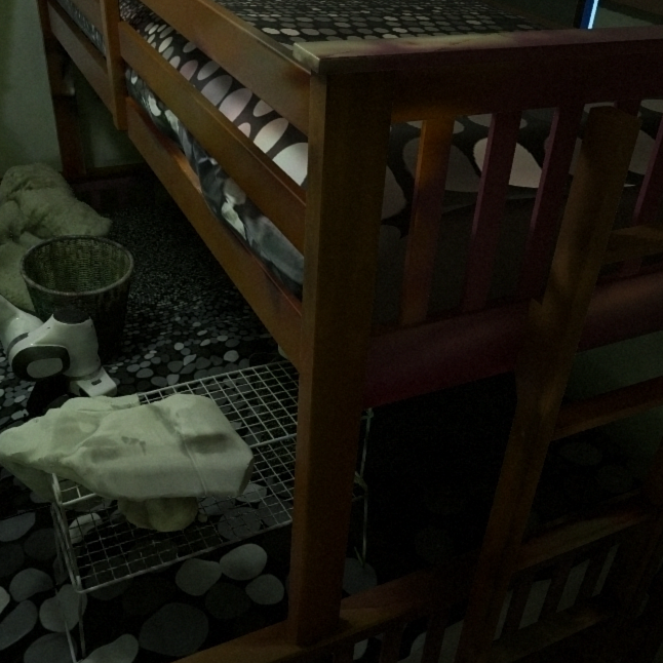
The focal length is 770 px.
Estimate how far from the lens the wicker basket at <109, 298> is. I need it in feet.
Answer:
It's roughly 6.4 ft from the lens.
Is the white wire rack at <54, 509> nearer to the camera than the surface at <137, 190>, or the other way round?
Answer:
The white wire rack at <54, 509> is in front.
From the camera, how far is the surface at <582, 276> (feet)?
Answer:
Approximately 3.1 ft.
